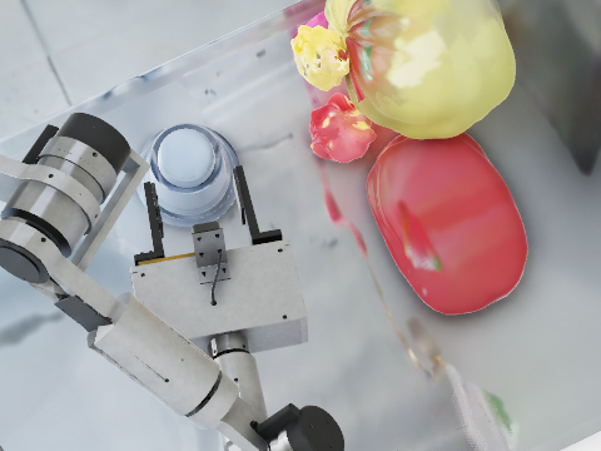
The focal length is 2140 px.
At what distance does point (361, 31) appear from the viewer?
2.03 meters

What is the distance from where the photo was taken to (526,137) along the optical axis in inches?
83.64

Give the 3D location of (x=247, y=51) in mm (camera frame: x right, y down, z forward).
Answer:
(-53, -173, 2129)

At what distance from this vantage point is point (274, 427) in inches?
68.07

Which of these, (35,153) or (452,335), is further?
(452,335)

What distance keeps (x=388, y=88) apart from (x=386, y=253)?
0.583ft

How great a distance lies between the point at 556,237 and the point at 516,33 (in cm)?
21.0

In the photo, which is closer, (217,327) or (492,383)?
(217,327)

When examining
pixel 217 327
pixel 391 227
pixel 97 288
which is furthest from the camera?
pixel 391 227

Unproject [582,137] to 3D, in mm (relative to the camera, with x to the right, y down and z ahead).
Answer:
(282, -88, 2127)

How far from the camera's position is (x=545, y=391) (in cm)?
208.5

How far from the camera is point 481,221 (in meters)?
2.07

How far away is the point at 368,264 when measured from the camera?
2.10 meters

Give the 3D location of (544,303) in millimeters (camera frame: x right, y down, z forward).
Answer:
(240, 77, 2099)

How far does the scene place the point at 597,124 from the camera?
212.9 cm

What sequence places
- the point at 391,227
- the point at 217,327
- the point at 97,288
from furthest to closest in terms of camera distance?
the point at 391,227 > the point at 217,327 > the point at 97,288

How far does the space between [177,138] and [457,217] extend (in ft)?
0.94

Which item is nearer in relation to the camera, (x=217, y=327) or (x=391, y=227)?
(x=217, y=327)

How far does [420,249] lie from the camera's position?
2.06 m

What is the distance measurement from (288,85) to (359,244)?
0.17 meters

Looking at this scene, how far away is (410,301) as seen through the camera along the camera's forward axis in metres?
2.09

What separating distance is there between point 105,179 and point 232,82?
458mm

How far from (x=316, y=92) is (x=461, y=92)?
17.3cm
